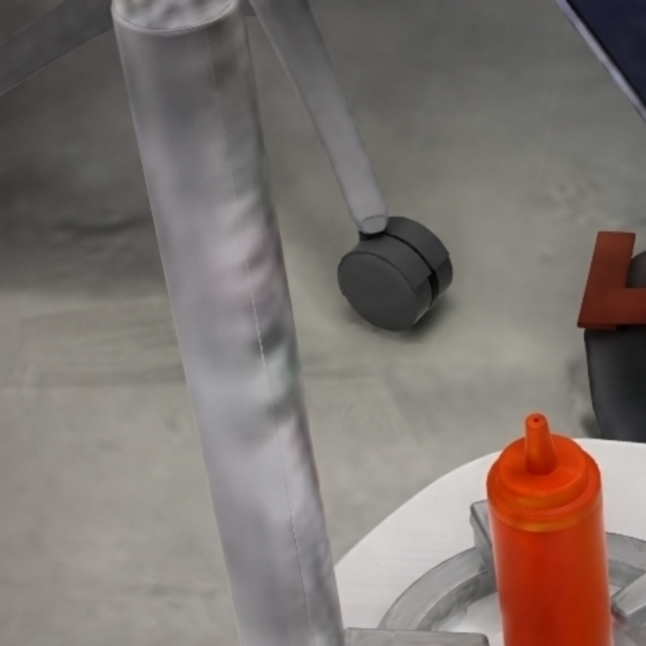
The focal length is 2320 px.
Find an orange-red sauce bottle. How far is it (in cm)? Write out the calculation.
Position in the image: (547, 473)
Edges: (491, 535), (604, 527)
Apparent size = sqrt((604 - 491)^2 + (535 - 527)^2) = 113 px
Actual size: about 3.5 cm
Depth = focal length * actual size / apparent size = 2320 * 3.5 / 113 = 71.9 cm
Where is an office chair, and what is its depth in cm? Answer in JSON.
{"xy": [388, 253], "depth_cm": 158.6}
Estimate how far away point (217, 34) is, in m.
0.44
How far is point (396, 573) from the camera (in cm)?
81.9
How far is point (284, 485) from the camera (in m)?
0.51
